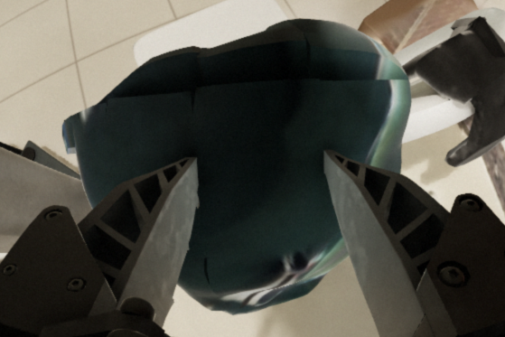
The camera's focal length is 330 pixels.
1. Shift needed to aim at the black cloth at (453, 74), excluding any forward motion? Answer in a sentence.
Slide 11.0 cm to the right and 3.0 cm up.
2. How far does the TCP still need to travel forward to reach the level of the black cloth at (453, 74)? Tell me briefly.
4.9 cm forward.
